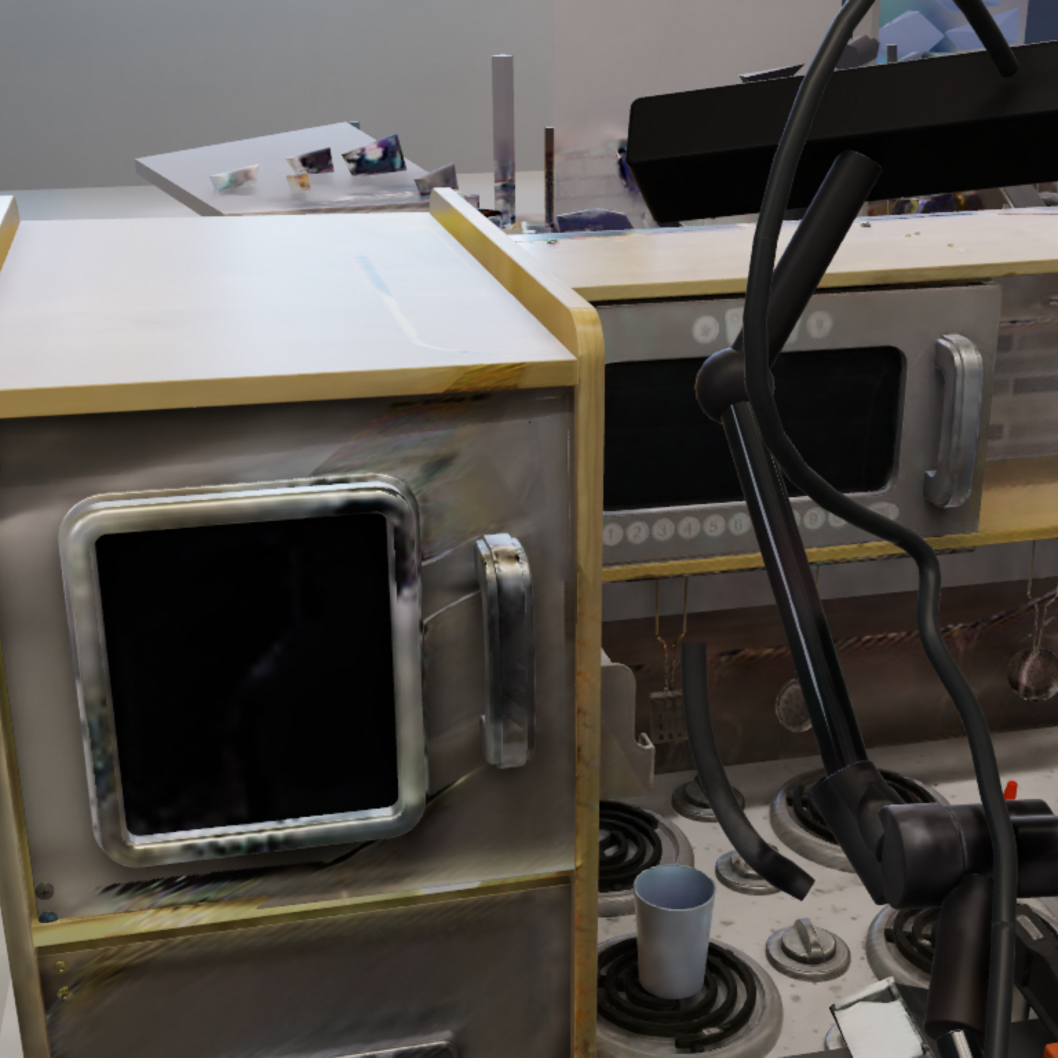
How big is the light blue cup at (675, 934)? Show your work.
True size ≈ 7.8 cm
Endpoints: (675, 864), (675, 999)
Size in pixels = 999 - 864 = 135 px
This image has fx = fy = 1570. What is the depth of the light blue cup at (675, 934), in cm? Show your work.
Depth = focal length × true size / size in pixels = 1570 × 7.8 / 135 = 90.7 cm
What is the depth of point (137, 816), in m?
0.708
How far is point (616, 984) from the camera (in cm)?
95.5
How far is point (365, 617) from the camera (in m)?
0.699
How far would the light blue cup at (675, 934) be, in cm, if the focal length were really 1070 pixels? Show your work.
Depth = focal length × true size / size in pixels = 1070 × 7.8 / 135 = 61.8 cm
